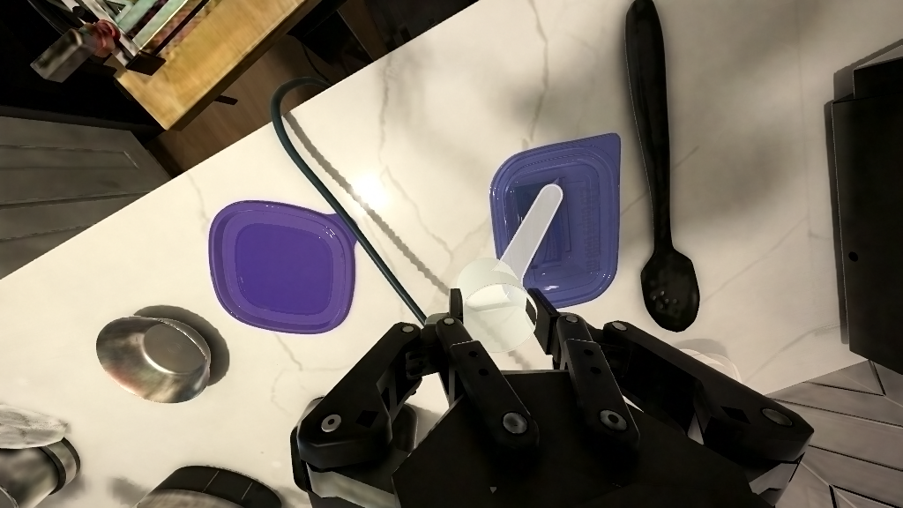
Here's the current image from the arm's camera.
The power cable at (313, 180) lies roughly 9 inches from the fingertips.
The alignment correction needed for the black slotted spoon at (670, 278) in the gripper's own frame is 10 inches right and 2 inches down.
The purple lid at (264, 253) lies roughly 12 inches from the fingertips.
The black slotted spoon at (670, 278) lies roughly 12 inches from the fingertips.
